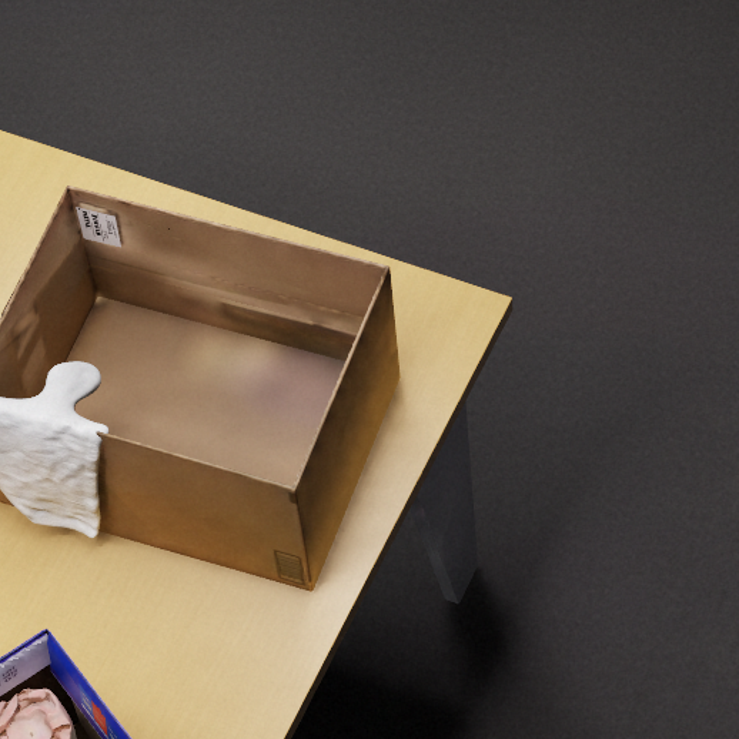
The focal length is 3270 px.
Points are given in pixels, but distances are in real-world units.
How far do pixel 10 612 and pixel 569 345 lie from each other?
1407mm

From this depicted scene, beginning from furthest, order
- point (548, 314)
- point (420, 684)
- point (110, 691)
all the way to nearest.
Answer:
point (548, 314), point (420, 684), point (110, 691)

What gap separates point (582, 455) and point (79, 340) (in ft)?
3.498

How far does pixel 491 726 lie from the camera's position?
5050mm

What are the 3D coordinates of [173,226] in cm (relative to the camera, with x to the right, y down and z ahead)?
(-26.4, -19.3, 439.2)

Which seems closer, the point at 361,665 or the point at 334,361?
the point at 334,361

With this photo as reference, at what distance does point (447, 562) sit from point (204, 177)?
100.4 cm

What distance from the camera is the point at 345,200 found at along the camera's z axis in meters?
5.640

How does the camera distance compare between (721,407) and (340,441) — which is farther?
(721,407)

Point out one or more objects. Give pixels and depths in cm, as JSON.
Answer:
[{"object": "pale pink cloth", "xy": [24, 728], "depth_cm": 410.8}, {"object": "brown cardboard box", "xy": [200, 354], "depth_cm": 455.6}, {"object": "white cloth", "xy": [30, 428], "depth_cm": 420.5}]

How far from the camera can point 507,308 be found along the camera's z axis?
15.014 ft

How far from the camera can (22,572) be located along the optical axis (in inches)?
172.60

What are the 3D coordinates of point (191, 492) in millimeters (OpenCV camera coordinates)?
(-230, 160, 4223)

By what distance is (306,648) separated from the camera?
429.0cm

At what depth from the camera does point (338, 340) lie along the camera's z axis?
4492mm

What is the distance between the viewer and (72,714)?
422.7 cm

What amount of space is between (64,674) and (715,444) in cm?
157.9

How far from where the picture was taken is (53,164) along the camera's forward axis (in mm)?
4771
